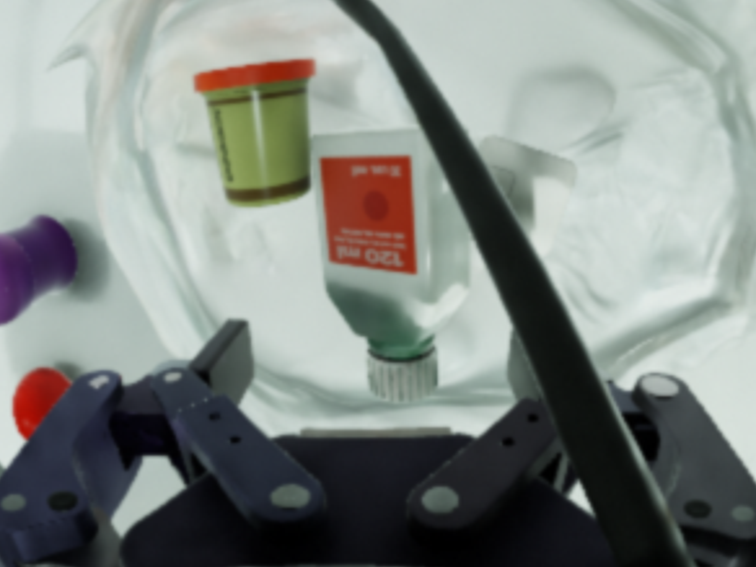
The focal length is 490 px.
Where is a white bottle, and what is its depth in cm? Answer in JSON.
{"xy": [425, 257], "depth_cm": 17.3}
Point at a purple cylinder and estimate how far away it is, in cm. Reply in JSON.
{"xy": [58, 249], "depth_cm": 21.9}
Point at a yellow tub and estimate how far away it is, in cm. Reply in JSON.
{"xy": [262, 128], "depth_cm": 17.4}
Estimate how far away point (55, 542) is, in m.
0.060
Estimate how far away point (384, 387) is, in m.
0.206
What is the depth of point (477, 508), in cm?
6.7
